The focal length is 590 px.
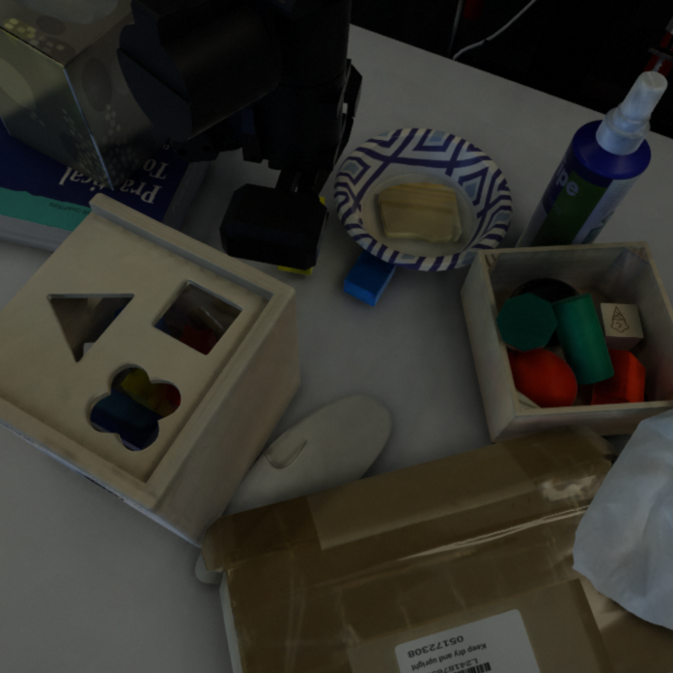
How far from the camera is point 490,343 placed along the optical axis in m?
0.428

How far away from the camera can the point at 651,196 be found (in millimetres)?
553

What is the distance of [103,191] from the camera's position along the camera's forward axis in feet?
1.571

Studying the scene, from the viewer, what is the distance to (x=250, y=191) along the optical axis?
0.371 m

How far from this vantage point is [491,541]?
0.357 metres

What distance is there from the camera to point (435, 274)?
50.7 centimetres

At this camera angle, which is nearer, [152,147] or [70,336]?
[70,336]

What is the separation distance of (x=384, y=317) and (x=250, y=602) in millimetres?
242

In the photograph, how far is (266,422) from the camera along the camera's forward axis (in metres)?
0.407

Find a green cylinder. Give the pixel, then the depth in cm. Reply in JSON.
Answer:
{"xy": [592, 345], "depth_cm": 41.7}

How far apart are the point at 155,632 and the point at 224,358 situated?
19.3 cm

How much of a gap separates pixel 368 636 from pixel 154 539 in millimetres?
161

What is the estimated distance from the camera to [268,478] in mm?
416

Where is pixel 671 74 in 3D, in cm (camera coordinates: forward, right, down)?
(173.1, 97.8, -76.4)

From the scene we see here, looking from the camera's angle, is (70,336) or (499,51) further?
(499,51)

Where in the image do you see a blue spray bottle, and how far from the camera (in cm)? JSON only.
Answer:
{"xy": [574, 185], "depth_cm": 40.7}

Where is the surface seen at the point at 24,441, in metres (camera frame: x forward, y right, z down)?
(0.430, -0.227, 0.077)

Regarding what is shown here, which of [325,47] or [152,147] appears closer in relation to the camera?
[325,47]

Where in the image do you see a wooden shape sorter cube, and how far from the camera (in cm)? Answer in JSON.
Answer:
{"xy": [104, 272], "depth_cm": 34.4}

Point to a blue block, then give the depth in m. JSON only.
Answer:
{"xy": [373, 275], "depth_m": 0.482}

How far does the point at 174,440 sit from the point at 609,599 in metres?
0.267

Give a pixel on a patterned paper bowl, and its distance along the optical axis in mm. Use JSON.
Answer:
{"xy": [378, 170], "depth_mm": 535}
